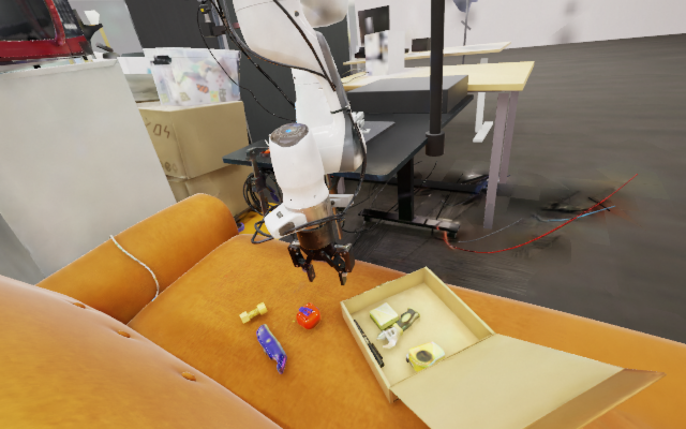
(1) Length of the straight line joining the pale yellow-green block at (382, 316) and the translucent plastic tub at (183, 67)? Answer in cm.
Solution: Roughly 158.9 centimetres.
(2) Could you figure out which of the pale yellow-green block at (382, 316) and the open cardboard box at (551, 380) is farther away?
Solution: The pale yellow-green block lies farther out.
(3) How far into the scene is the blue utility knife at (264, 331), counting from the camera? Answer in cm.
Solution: 78.3 centimetres from the camera.
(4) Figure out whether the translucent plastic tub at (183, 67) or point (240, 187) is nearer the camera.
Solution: The translucent plastic tub at (183, 67) is in front.
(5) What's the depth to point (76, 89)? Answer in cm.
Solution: The camera is 96.0 centimetres from point (76, 89).
